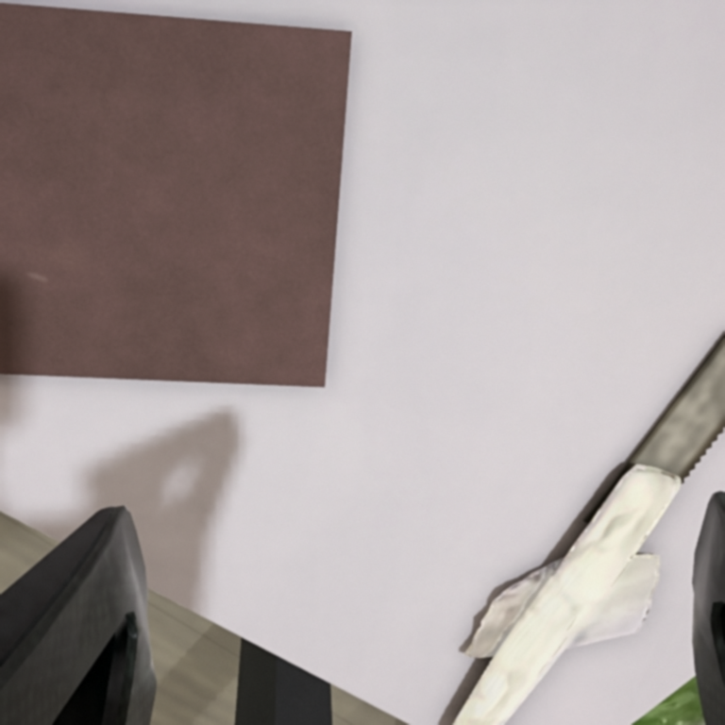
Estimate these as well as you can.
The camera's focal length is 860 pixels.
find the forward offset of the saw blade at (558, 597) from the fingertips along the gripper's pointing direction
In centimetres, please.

12.1 cm

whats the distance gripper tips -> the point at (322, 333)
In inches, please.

5.8 in

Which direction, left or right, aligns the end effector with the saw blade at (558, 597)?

Right

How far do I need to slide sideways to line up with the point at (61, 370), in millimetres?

91 mm to the left

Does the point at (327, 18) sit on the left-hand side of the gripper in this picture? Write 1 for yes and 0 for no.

1

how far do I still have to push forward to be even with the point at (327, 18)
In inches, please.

5.9 in

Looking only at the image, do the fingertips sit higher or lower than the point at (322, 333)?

Lower

